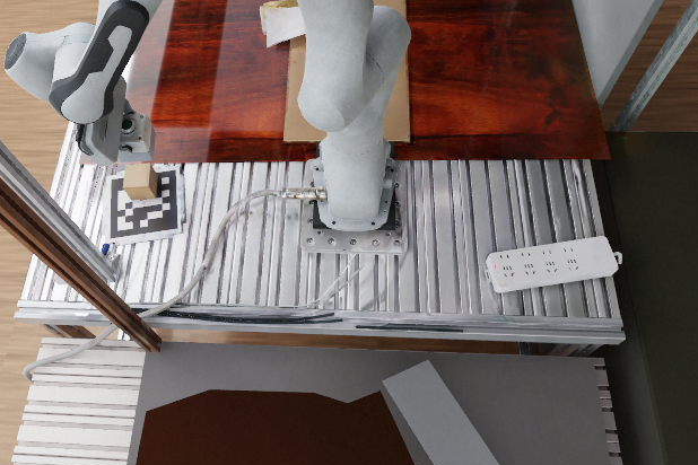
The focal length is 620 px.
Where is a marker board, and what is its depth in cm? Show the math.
Position in the image: (157, 224)
Edge pixels: (103, 211), (185, 198)
Apparent size = √((185 - 103)² + (211 - 198)²) = 83 px
True size ≈ 18.6 cm
Distance from the camera = focal length × true size / apparent size = 620 × 18.6 / 83 = 138.9 cm
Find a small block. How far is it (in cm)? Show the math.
Position in the image: (146, 189)
Edge pixels: (139, 163), (141, 199)
Apparent size = √((141 - 139)² + (199 - 163)²) = 36 px
True size ≈ 8.0 cm
Distance from the camera = focal length × true size / apparent size = 620 × 8.0 / 36 = 137.8 cm
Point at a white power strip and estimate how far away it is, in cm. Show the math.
Position in the image: (581, 264)
Edge pixels: (485, 274), (613, 254)
Apparent size = √((613 - 485)² + (274 - 254)²) = 130 px
True size ≈ 24.4 cm
Distance from the camera = focal length × true size / apparent size = 620 × 24.4 / 130 = 116.4 cm
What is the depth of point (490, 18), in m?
1.565
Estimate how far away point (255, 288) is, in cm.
127.9
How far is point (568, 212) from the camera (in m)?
1.310
